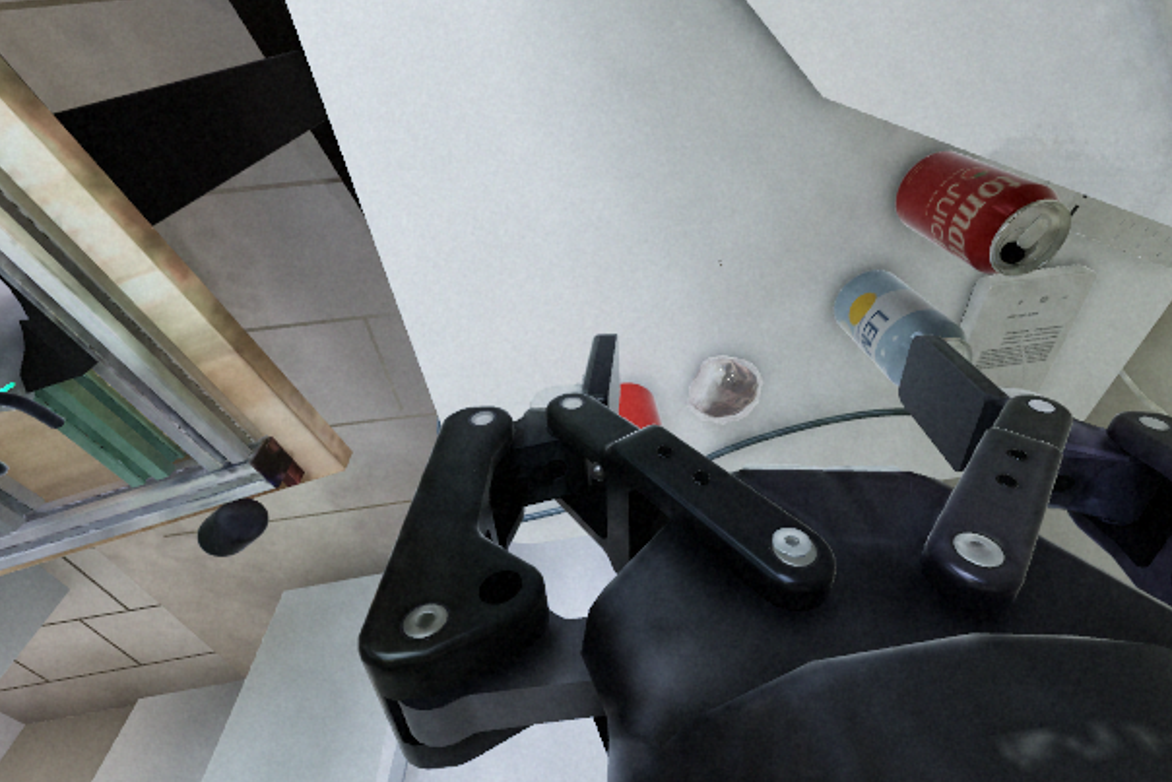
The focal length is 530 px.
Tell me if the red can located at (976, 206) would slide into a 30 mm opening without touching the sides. No
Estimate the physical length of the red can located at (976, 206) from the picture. Approx. 124 mm
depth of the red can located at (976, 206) Approx. 370 mm
